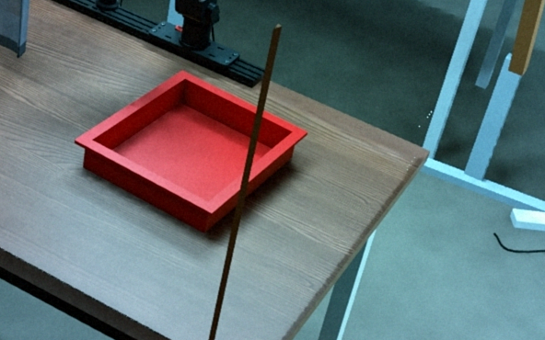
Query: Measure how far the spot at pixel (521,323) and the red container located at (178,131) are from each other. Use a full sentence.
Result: The red container located at (178,131) lies at a distance from the spot at pixel (521,323) of about 4.5 ft.
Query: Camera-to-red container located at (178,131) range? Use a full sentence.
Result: The picture puts the red container located at (178,131) at a depth of 7.1 ft.
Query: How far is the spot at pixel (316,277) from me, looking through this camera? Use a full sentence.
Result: The spot at pixel (316,277) appears at a camera distance of 6.3 ft.
